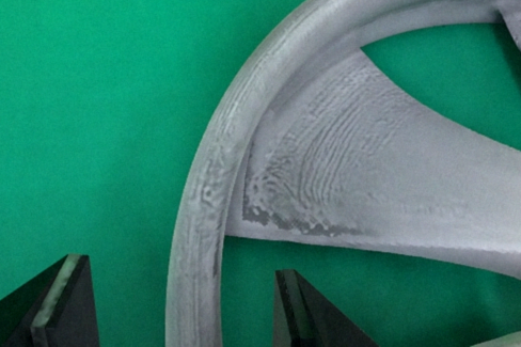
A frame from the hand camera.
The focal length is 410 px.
Q: Tell me whether point (488, 152) sits left of the fingers. (Y/N)
A: N
Q: Before grasping point (428, 184), what lateral and vertical alignment move is needed? No need to be exact. Tell me briefly.
A: About 3 inches right and 0 inches up.
Q: How far forward along the gripper's axis does point (488, 152) sit relative to the gripper's fingertips? No need to be exact. Tell me briefly.
A: 2 inches along the approach axis.
Q: Question for the scene: gripper goes 0.8 inches ahead in its facing direction — is point (428, 184) still beyond it? (Y/N)
A: Y
Q: Identify whether the end effector should move up or down in the wrist image to point at point (488, 152). Tell me briefly.
A: Up, toward point (488, 152).
